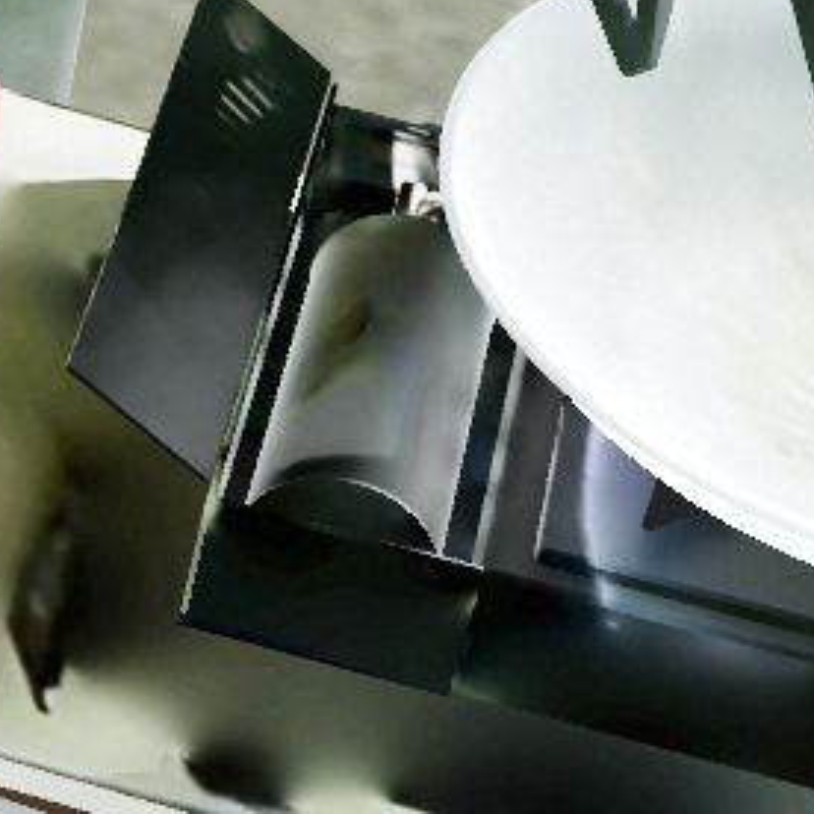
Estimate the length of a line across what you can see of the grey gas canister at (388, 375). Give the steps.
True span ≈ 6.5 cm
Endpoints: (289, 349), (474, 398)
Span in pixels = sqrt((474 - 289)^2 + (398 - 349)^2) = 191 px
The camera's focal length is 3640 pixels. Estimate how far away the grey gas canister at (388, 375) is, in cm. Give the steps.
Depth = focal length * true span / span in pixels = 3640 * 6.5 / 191 = 123.9 cm
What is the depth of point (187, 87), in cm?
129.8
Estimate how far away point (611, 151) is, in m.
1.257
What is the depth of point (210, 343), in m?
1.222
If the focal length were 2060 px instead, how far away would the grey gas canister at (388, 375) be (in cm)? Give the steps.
Depth = focal length * true span / span in pixels = 2060 * 6.5 / 191 = 70.1 cm
